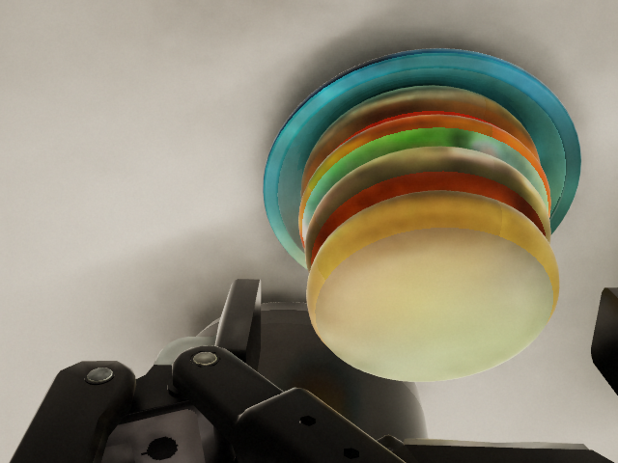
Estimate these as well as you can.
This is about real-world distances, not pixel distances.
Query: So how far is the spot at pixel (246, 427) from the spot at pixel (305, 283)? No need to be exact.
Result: About 15 centimetres.
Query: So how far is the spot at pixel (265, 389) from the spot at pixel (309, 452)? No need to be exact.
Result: About 2 centimetres.
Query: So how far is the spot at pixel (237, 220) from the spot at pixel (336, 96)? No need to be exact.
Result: About 7 centimetres.
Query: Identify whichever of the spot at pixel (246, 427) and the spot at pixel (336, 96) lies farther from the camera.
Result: The spot at pixel (336, 96).
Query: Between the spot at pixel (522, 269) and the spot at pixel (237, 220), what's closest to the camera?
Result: The spot at pixel (522, 269).
